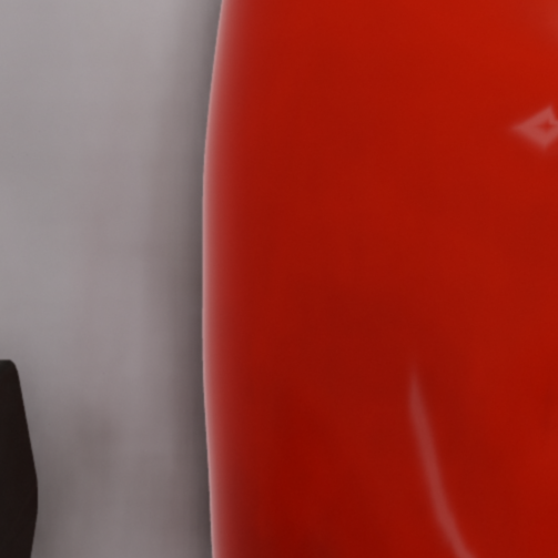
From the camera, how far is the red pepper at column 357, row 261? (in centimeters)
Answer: 9.7 centimeters.
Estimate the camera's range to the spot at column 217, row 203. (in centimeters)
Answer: 11.0 centimeters.
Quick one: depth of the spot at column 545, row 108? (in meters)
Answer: 0.098 meters.
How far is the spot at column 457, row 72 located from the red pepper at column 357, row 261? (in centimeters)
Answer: 1.8 centimeters.
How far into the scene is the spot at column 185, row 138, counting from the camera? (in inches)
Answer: 5.7 inches.
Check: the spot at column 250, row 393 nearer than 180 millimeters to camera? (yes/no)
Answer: Yes.
